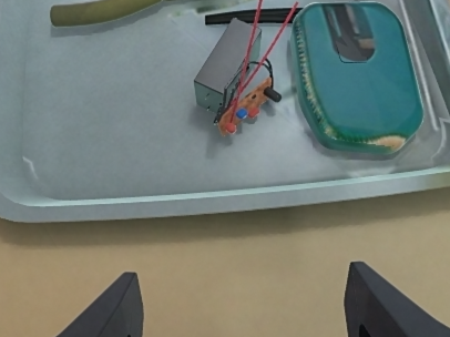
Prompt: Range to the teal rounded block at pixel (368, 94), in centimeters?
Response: 26.9cm

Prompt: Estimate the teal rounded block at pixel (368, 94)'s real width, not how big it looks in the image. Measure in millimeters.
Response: 71mm

